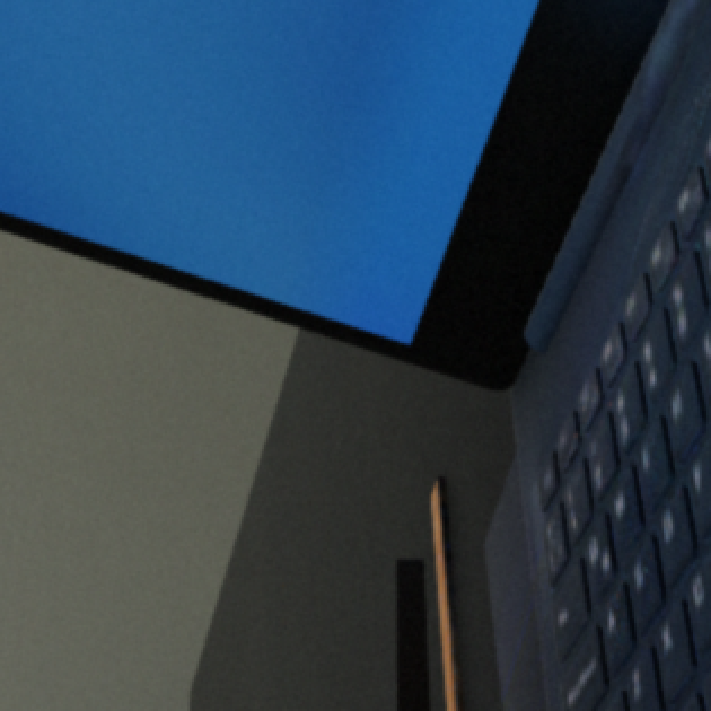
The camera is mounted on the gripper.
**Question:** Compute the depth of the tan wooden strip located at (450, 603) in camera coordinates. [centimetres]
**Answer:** 67.6 centimeters.

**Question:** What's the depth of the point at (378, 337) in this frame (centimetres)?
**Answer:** 49.6 centimeters.

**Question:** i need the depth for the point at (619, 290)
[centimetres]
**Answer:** 42.4 centimeters.

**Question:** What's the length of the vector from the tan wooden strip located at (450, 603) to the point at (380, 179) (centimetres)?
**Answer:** 25.6 centimeters.

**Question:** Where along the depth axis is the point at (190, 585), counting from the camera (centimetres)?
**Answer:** 148.4 centimeters.

